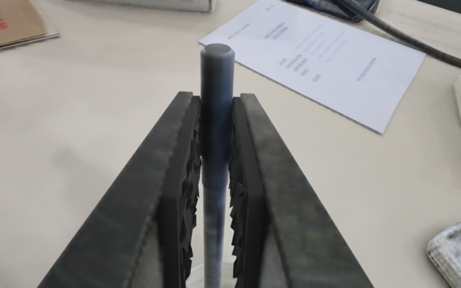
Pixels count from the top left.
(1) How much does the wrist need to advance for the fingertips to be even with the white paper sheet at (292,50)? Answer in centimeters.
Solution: 41.8
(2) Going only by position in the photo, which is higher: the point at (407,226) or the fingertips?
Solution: the fingertips
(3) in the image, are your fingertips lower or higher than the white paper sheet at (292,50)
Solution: lower
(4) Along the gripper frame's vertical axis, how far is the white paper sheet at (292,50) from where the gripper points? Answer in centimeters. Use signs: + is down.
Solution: 2.4
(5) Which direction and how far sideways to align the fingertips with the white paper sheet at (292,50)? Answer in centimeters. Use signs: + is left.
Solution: -11.4
